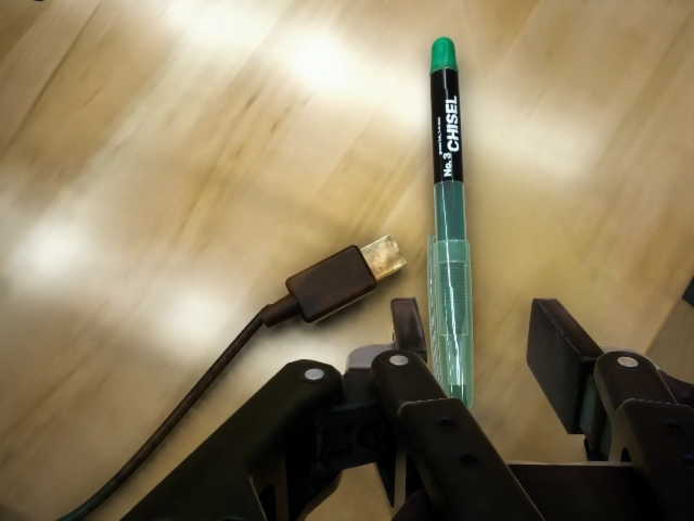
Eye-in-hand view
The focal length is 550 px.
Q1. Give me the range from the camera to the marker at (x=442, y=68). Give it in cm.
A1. The marker at (x=442, y=68) sits about 19.8 cm away.

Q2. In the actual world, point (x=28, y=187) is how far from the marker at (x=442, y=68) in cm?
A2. About 15.7 cm apart.

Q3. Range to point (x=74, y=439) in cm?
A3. Approximately 18.3 cm.

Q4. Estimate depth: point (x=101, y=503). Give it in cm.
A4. Close to 17.6 cm.

